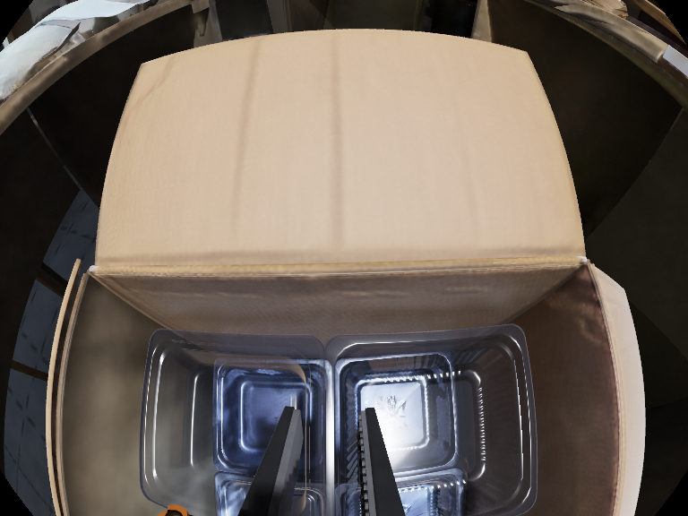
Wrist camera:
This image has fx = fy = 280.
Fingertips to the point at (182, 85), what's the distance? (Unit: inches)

7.2 inches.

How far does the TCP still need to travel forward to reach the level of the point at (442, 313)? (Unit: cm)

2.4 centimeters.

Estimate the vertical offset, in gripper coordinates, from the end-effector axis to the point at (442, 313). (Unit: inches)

Up by 1.9 inches.

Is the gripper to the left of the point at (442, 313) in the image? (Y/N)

Y.

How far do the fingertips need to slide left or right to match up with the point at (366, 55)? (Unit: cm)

Right by 1.7 centimeters.

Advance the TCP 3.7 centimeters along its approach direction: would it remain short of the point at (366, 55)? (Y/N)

N.

